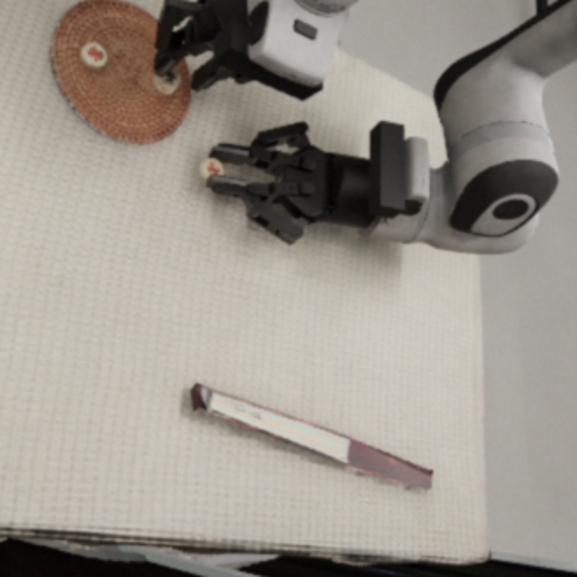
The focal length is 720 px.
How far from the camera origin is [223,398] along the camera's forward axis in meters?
0.676

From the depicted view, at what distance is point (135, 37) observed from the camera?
709mm

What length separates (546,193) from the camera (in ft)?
2.270

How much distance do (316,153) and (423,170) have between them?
116 millimetres

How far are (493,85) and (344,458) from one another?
1.326 ft

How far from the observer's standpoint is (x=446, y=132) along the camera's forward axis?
2.426ft

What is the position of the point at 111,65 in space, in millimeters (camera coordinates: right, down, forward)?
(-176, -222, 685)

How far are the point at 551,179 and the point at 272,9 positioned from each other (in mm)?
323

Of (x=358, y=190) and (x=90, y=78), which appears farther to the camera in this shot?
(x=358, y=190)

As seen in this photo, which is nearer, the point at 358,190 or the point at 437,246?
the point at 358,190

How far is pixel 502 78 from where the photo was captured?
0.711 m

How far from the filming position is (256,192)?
0.711m

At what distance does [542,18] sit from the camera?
67.4cm

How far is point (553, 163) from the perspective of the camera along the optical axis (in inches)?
27.03

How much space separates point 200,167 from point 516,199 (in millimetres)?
302

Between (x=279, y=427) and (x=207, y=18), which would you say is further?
(x=279, y=427)

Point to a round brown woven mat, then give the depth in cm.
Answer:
(127, 99), 69.0 cm

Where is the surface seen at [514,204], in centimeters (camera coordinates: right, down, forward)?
(20.9, -8.1, 69.5)
